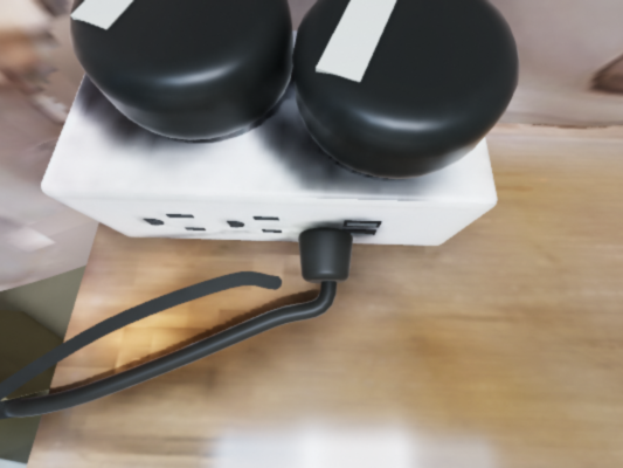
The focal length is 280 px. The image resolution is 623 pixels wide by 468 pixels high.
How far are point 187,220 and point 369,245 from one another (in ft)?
0.249

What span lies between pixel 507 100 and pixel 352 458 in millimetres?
125

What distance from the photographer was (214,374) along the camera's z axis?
0.114 metres

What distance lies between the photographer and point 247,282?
124 mm

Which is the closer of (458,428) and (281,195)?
(281,195)

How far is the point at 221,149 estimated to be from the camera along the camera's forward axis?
89mm

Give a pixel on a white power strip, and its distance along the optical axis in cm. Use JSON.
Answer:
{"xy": [255, 185], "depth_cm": 8.5}

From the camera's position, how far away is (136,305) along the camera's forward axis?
4.81 inches

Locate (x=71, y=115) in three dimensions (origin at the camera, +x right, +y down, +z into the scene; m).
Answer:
(-0.077, -0.038, 0.094)

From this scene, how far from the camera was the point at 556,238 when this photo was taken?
127 mm

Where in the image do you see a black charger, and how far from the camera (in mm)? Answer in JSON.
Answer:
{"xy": [423, 77], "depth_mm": 65}

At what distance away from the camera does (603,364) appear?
111mm

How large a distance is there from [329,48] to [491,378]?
5.11 inches

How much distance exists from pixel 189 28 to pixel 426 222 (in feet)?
0.287

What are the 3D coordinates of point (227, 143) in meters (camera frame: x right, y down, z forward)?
(-0.026, -0.028, 0.090)

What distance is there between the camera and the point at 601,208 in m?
0.131

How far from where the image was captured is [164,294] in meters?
0.124

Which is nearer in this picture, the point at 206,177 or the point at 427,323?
the point at 206,177
